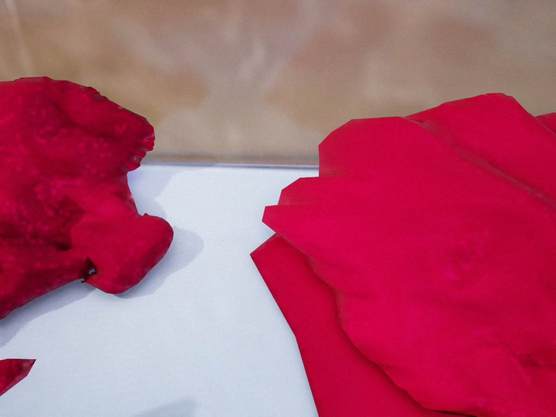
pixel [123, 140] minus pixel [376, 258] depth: 10 centimeters.
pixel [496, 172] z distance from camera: 26 centimeters.
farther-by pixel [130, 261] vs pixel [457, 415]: 6 centimeters.
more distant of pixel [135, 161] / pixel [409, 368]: Pixel [135, 161].
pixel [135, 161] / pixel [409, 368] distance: 23 centimeters.
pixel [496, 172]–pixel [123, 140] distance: 23 centimeters.
